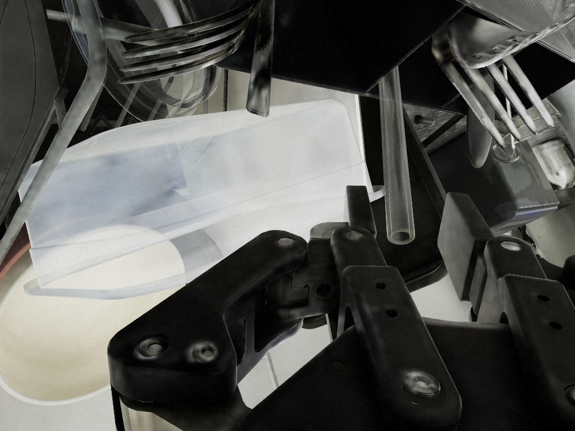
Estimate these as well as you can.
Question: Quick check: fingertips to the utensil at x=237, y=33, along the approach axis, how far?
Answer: 0.8 centimeters

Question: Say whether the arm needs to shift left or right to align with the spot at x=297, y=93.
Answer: Left

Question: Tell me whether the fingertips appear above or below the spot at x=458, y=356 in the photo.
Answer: Above

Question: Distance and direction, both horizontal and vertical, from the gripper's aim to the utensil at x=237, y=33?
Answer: 6.0 centimeters left, 6.0 centimeters up

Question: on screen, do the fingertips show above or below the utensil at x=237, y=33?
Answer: Below

